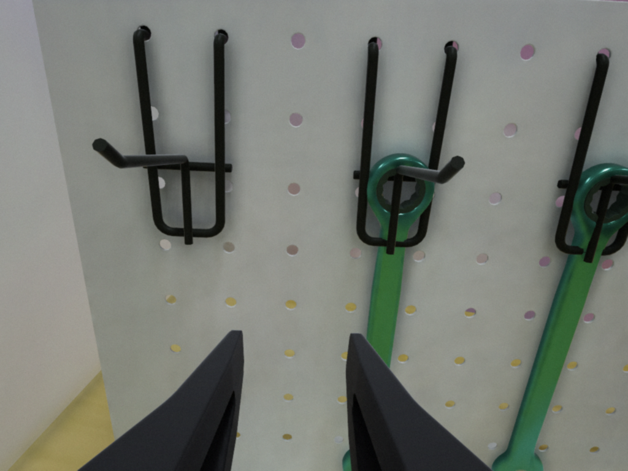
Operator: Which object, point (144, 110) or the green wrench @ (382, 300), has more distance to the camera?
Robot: That's the green wrench @ (382, 300).
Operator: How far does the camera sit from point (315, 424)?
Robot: The depth is 20.6 cm.
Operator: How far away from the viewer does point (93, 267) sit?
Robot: Its depth is about 17.4 cm.
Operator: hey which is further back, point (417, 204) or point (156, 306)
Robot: It's point (156, 306).
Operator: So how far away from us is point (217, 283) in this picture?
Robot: I'd say 17.6 cm.
